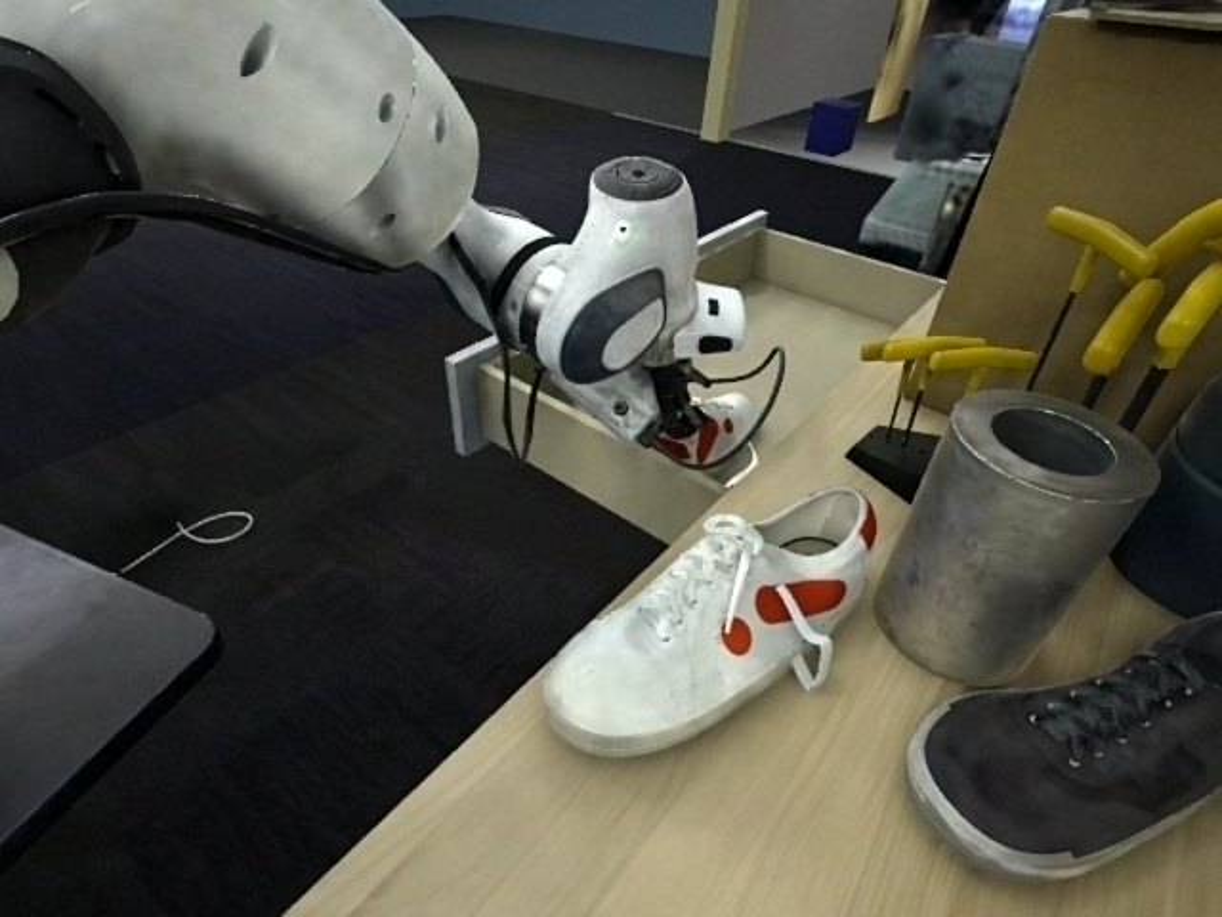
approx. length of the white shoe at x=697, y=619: 21.8 centimetres.
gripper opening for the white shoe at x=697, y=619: 9.3 centimetres.
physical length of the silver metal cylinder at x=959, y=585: 18.0 centimetres.
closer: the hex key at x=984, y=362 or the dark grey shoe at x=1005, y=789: The dark grey shoe.
